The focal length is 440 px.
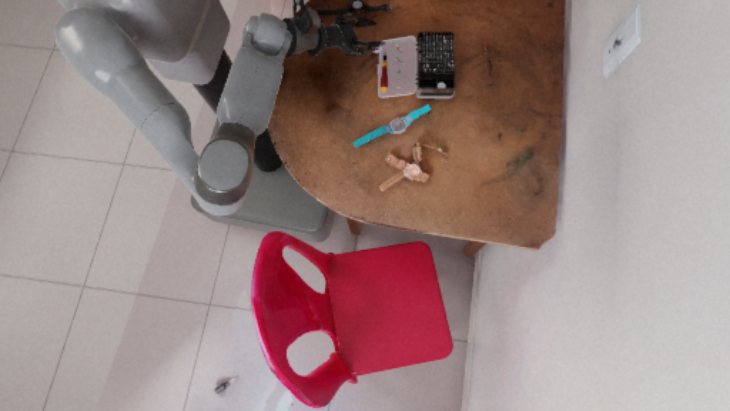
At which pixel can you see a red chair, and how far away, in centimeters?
[382,301], 148.9 centimeters

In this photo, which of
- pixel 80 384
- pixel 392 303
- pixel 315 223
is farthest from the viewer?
pixel 80 384

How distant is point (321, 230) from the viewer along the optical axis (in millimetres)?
1795

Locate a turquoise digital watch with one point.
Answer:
(375,133)

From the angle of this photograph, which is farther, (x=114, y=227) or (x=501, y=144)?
(x=114, y=227)

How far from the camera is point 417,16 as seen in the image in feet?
3.848

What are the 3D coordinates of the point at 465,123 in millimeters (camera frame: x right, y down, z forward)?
(248, -202, 1078)

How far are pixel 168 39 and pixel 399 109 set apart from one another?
0.538 m

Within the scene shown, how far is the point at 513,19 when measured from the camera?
3.790ft

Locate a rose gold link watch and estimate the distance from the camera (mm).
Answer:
(409,169), 1026 mm

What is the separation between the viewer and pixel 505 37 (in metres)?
1.141

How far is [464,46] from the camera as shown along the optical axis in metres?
1.139

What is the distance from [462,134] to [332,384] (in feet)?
2.586

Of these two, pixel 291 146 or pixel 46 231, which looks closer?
pixel 291 146

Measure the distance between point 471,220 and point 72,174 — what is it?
207.2 centimetres

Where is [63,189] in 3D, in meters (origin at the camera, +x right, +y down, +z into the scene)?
(-1.487, -0.081, 2.154)

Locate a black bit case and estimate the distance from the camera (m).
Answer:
[431, 54], 1.085 m

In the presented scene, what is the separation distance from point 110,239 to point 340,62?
5.126ft

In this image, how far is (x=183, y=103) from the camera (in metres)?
2.257

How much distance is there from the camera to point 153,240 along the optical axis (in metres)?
2.057

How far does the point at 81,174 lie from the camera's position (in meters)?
2.171
